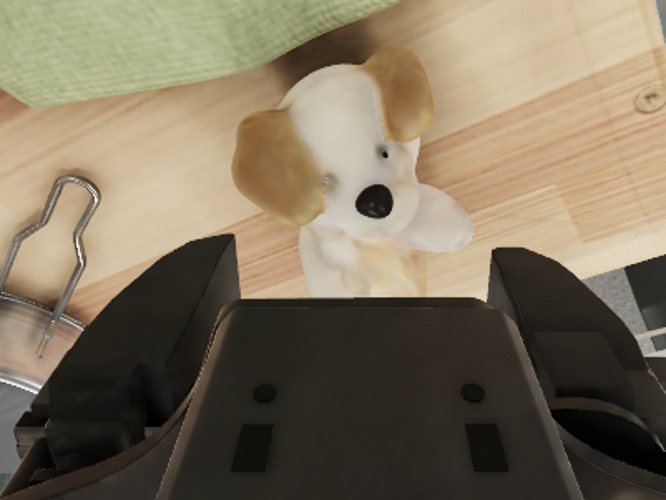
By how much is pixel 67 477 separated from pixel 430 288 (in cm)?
15.2

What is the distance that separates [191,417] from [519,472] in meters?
0.023

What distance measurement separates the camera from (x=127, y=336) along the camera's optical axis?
9.3cm

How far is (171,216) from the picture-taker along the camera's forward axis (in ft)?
0.622

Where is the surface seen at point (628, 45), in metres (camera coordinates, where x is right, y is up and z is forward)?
(0.068, 0.047, 0.141)

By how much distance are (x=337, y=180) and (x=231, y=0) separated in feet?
0.139

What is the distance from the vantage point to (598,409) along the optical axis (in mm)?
74

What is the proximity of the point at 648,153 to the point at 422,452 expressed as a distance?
0.151 metres

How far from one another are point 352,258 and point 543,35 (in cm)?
6.9

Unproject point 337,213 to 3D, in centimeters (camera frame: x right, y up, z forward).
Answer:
(0.1, 0.8, 13.2)

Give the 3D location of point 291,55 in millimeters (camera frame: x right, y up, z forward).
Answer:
(-10, 46, 147)

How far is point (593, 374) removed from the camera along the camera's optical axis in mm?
84

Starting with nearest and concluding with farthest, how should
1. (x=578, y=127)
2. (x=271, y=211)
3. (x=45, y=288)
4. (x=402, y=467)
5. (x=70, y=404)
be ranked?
(x=402, y=467) → (x=70, y=404) → (x=271, y=211) → (x=578, y=127) → (x=45, y=288)

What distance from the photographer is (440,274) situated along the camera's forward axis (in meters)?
0.205

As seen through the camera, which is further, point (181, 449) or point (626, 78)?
point (626, 78)

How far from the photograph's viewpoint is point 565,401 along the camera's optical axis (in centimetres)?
7.4

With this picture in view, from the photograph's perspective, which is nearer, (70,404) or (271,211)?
(70,404)

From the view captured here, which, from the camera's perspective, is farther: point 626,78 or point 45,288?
point 45,288

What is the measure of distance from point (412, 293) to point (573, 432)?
0.320 feet

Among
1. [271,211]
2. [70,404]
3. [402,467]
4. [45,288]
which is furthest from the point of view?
[45,288]

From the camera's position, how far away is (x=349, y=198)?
0.129 meters

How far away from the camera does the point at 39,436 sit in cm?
9.1

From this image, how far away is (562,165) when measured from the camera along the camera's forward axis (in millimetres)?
168
